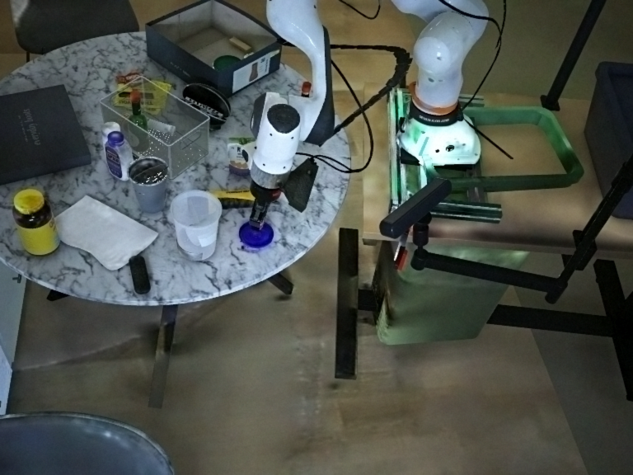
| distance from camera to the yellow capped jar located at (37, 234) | 150 centimeters |
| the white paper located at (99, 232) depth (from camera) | 163 centimeters |
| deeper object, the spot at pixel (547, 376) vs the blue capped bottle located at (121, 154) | The spot at pixel (547, 376) |
